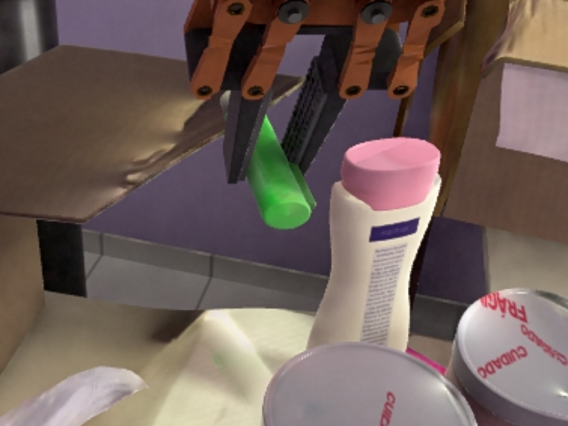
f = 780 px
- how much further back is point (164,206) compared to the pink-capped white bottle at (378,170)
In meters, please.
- 1.73 m
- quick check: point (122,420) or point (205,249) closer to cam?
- point (122,420)
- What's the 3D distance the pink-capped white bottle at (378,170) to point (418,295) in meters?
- 1.76 m
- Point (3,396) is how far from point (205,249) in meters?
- 1.70 m
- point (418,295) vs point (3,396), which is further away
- point (418,295)
